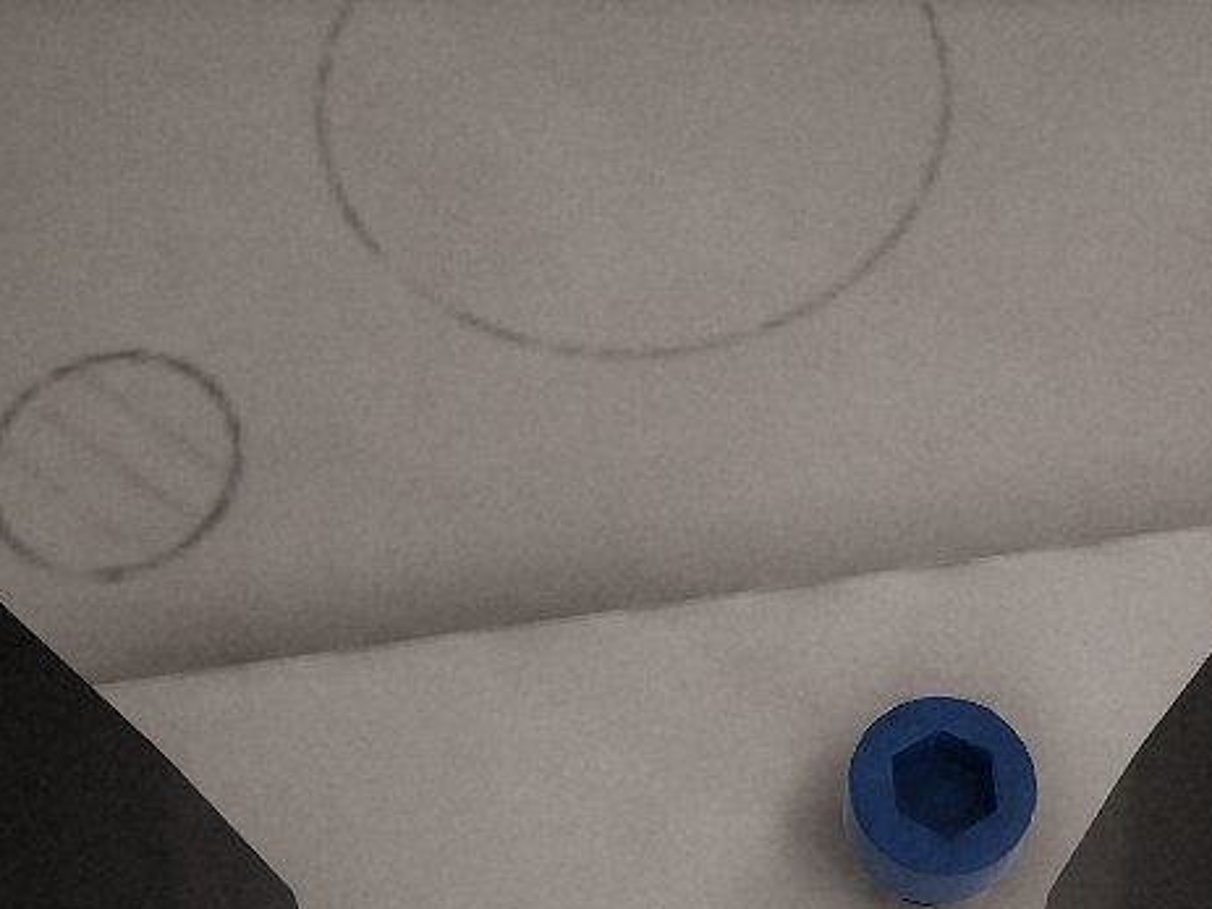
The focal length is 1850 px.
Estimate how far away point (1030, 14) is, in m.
0.185
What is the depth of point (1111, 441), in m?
0.166
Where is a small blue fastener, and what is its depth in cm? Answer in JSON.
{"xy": [933, 836], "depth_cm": 12.2}
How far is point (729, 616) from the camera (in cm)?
14.4
